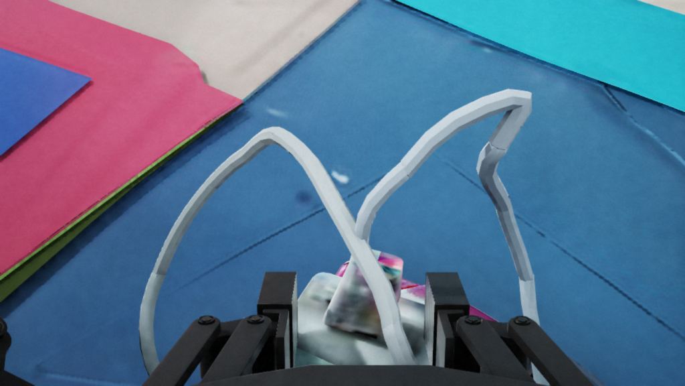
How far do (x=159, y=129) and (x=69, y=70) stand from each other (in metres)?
0.074

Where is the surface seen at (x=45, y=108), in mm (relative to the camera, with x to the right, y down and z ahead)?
(-148, -42, 391)

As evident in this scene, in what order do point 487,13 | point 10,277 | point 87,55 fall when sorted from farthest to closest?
point 487,13
point 87,55
point 10,277

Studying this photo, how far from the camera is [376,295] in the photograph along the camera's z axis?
0.172m

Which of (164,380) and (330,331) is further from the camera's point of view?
(330,331)

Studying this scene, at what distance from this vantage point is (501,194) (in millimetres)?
190

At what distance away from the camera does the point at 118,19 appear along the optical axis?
0.462 meters

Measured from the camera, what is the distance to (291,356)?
0.589 ft

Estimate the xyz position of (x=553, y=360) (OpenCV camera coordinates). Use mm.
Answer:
(41, 32, 151)

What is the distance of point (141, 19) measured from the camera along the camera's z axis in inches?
18.17

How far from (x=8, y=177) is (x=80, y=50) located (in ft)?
0.333

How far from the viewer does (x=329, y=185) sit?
190mm

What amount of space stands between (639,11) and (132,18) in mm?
303

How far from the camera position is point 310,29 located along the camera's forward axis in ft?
1.495

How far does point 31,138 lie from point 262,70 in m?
0.124

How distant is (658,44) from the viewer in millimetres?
447

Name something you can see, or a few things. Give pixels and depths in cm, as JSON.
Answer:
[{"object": "white cord", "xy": [520, 101], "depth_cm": 16.4}, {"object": "lime paper sheet", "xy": [51, 240], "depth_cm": 33.3}]

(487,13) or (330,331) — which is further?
(487,13)
